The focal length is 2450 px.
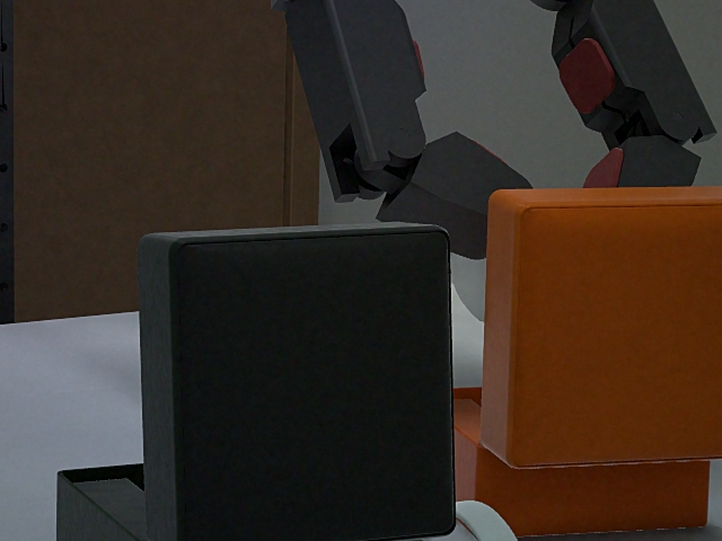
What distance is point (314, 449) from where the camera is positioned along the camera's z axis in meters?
0.805

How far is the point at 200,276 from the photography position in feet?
2.586

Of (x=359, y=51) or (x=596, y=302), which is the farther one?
(x=359, y=51)

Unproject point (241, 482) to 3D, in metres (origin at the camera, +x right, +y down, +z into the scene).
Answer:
(-0.039, 0.069, 0.796)

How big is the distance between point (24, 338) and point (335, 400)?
1.800ft

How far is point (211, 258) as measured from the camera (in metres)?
0.790

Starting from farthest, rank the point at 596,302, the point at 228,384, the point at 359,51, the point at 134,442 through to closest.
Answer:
the point at 134,442 > the point at 359,51 > the point at 596,302 > the point at 228,384

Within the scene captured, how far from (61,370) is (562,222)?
0.410 meters

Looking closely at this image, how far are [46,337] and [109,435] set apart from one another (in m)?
0.215

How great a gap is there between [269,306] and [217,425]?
4.2 centimetres

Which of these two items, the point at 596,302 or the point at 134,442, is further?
the point at 134,442

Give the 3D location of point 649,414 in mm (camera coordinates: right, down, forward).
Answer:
(111, 55, 944)

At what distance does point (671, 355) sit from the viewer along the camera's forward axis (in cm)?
94.2

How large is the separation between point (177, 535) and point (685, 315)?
0.243 metres

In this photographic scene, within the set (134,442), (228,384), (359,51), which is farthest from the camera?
(134,442)

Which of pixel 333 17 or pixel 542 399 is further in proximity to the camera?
pixel 333 17

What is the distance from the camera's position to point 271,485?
0.800 meters

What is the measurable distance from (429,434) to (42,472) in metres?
0.290

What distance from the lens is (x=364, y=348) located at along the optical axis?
81.1 cm

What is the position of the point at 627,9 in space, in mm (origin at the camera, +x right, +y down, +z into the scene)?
(118, -116, 1090)

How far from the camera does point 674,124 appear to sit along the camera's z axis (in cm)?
107.3

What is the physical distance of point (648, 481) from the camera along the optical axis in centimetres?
99.4

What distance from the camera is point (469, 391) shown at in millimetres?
1076
